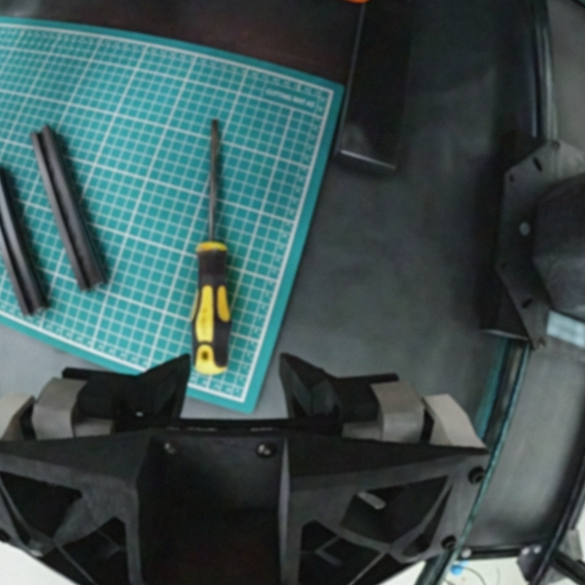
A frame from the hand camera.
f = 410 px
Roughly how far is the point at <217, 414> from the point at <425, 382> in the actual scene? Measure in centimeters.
That's roughly 18.1 centimeters.
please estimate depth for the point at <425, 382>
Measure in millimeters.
Maybe 350 millimeters.
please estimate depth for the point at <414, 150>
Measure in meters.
I'd say 0.356 meters.
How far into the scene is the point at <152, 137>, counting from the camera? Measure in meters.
Roughly 0.321 meters from the viewpoint.
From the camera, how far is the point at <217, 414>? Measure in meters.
I'd estimate 0.325 meters.
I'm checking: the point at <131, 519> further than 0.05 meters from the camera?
yep
